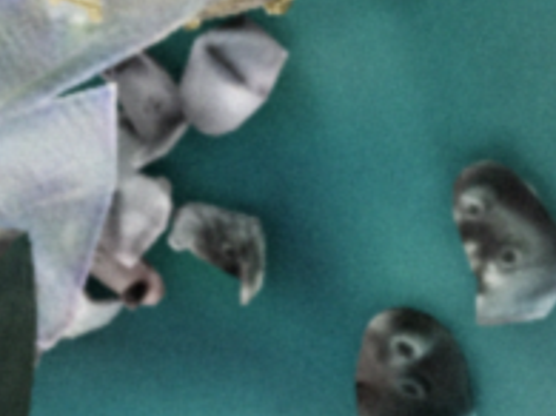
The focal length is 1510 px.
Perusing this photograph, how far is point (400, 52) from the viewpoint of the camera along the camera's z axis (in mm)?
296

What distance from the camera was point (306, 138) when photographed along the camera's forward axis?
1.054ft

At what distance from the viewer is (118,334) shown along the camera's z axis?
0.392 metres

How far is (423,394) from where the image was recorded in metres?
0.338

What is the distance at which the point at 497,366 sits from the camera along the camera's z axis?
0.328 meters

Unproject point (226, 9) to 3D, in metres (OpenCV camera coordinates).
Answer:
(-0.007, -0.029, 0.220)

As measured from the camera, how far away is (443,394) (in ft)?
1.111

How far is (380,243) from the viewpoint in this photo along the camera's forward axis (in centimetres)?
32.6

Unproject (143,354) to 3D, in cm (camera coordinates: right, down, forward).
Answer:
(-3.4, 3.7, 39.1)

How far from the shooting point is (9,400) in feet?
0.442

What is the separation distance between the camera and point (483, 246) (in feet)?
1.009

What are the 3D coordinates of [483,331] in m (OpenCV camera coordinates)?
(0.044, 0.027, 0.324)
